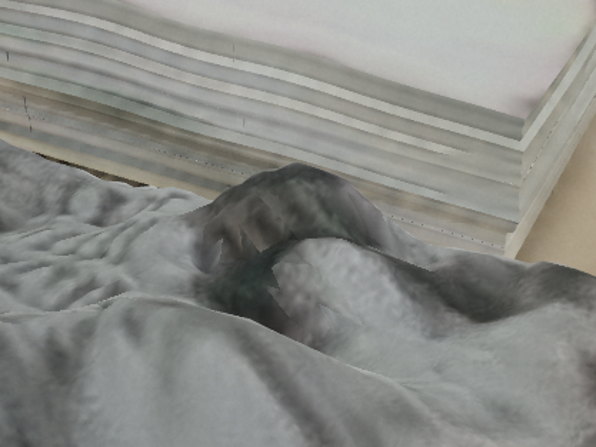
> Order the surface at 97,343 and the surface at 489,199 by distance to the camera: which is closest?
surface at 97,343
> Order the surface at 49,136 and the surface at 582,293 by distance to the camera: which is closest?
surface at 582,293
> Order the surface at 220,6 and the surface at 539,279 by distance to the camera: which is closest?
surface at 539,279
